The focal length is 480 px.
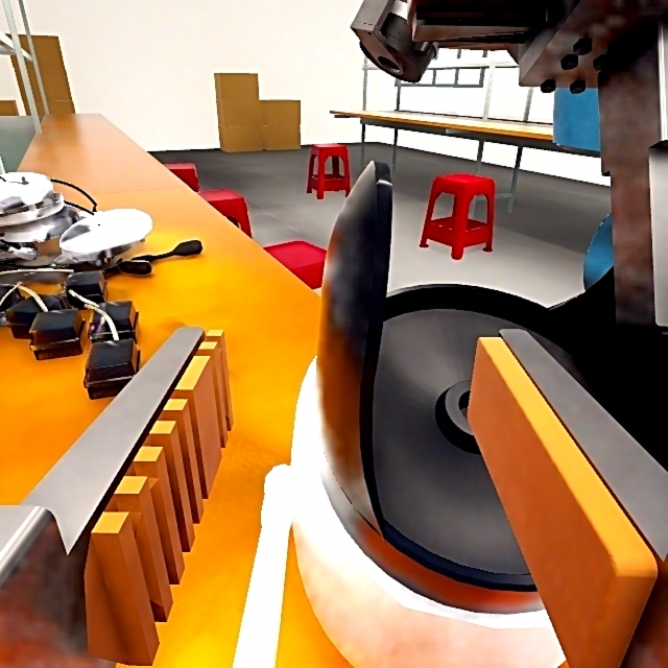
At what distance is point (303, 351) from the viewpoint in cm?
50.6

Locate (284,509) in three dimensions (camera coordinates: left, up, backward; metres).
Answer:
(0.015, -0.053, -0.145)

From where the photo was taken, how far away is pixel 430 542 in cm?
11.5

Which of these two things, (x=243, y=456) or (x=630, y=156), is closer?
(x=630, y=156)

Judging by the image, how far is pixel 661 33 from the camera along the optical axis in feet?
0.337

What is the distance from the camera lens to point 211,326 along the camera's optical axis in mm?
556

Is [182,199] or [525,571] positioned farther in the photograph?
[182,199]

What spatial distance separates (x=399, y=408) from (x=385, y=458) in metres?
0.019

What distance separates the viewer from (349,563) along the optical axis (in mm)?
120

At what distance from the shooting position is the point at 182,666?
0.232 metres

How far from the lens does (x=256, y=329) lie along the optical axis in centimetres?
55.0

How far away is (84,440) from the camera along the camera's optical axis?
4.6 cm

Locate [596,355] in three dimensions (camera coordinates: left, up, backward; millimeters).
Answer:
(-84, -7, -155)

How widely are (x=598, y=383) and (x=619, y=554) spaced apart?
13.5 cm

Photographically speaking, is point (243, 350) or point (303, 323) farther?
point (303, 323)

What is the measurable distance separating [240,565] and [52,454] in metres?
0.182

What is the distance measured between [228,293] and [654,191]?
1.889ft

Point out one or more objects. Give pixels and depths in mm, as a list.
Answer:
- white oval cover (24, 192): 621 mm
- flat white cover (78, 240): 658 mm
- black cord (187, 248): 762 mm
